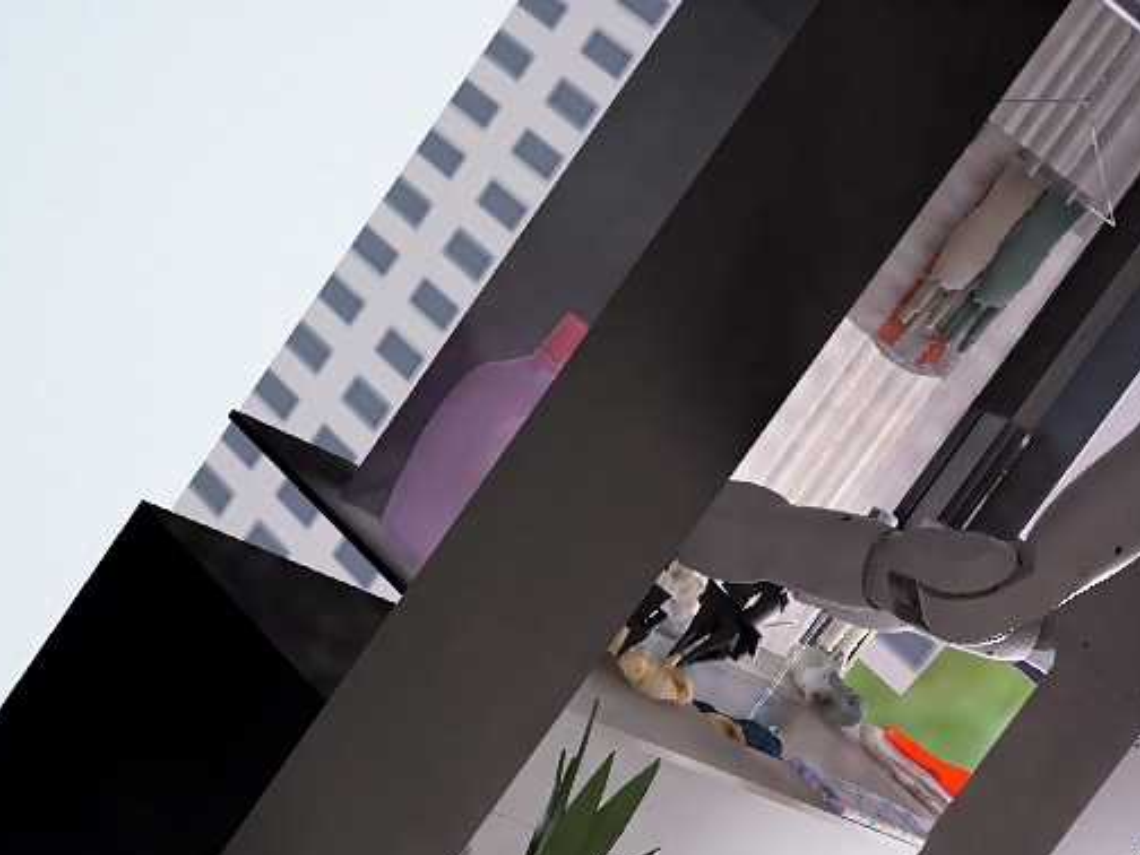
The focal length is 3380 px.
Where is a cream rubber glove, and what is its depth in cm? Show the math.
Pixel: (966, 261)
Endpoints: (907, 327), (1029, 175)
Span in the image = √((1029 − 907)² + (327 − 175)²) = 195 px
Physical span ≈ 24.2 cm
Distance from the camera = focal length × physical span ÷ span in the image = 3380 × 24.2 ÷ 195 = 419.5 cm
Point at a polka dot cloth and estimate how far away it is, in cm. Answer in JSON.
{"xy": [869, 810], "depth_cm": 432.7}
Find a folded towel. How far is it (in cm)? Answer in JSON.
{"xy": [903, 765], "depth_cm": 473.7}
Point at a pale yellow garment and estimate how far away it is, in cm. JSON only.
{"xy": [659, 670], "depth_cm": 417.6}
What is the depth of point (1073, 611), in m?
4.097
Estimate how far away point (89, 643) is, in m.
4.168
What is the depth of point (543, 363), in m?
3.962
